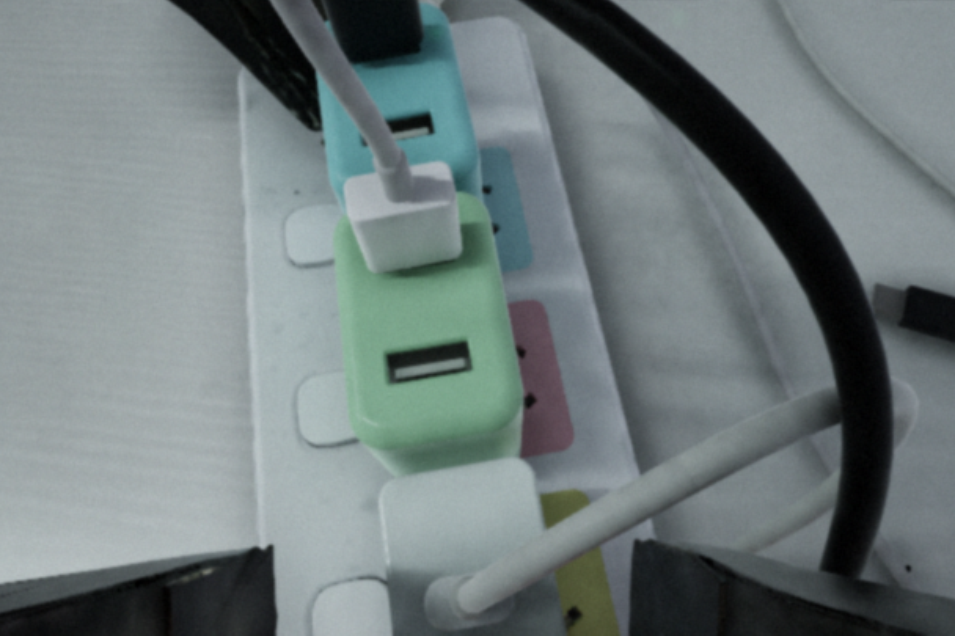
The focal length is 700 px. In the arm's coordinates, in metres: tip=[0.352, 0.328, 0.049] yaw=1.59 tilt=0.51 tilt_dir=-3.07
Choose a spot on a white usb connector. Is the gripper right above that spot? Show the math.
White usb connector: at (399, 234)
Going straight down, the gripper lands at: (459, 597)
Offset right in the picture ≈ -0.007 m
Offset up in the picture ≈ 0.046 m
Picture right, in the arm's axes = (cos(yaw), sin(yaw)) = (cos(1.59), sin(1.59)) = (-0.019, 1.000)
Picture up, in the arm's axes = (-sin(yaw), cos(yaw)) = (-1.000, -0.019)
Move = offset right * picture right + offset up * picture up = -0.007 * (-0.019, 1.000) + 0.046 * (-1.000, -0.019) = (-0.046, -0.008) m
Target = tip + move = (0.352, 0.328) + (-0.046, -0.008) = (0.306, 0.320) m
Distance to move = sqrt((-0.046)^2 + (-0.008)^2) = 0.047 m
Lined up (within 0.02 m)? 0.047 >= 0.02, so no
